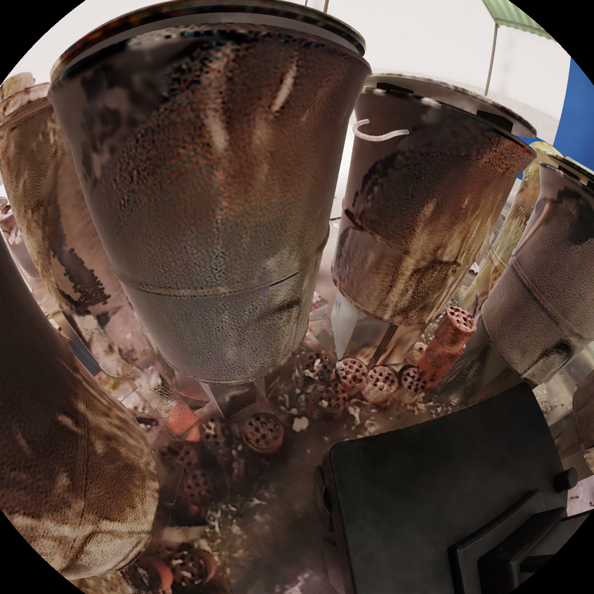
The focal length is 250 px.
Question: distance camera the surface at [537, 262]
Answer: 37.3 cm

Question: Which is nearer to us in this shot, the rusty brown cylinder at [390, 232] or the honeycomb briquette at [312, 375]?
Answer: The rusty brown cylinder

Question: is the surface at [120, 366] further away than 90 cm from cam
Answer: No

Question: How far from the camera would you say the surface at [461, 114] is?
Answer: 23.3 cm

